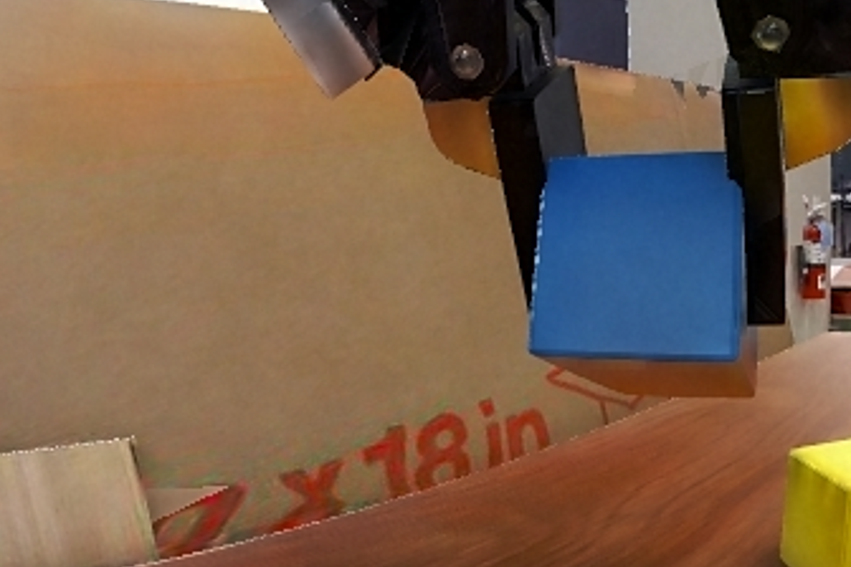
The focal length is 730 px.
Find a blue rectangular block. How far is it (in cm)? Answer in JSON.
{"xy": [657, 307], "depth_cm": 9.2}
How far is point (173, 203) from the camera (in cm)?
20.5
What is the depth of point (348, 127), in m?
0.258
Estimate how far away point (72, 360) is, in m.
0.171
